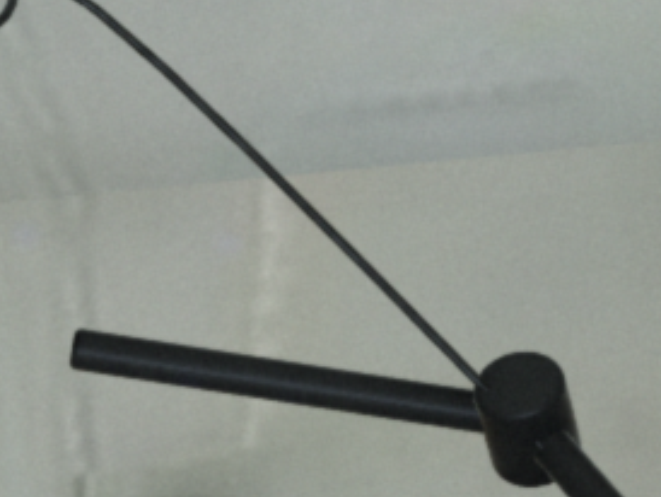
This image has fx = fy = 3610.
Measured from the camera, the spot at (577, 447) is 1.53 m away.
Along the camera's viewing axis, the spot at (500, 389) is 1.53 m out.
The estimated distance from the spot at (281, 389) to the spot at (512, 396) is 0.10 m.
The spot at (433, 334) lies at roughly 1.54 m from the camera.
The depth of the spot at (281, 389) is 1.53 m.
